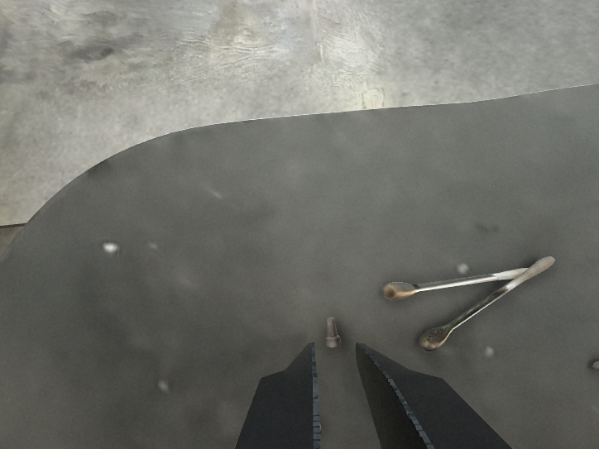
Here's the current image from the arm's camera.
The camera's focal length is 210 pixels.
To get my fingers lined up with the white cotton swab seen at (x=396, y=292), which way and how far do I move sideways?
right 29mm
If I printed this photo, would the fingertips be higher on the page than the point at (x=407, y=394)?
yes
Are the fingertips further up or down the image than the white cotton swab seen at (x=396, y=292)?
down
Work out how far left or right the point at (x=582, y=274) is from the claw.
right 122mm
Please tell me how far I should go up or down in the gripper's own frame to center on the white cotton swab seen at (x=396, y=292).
up 20mm
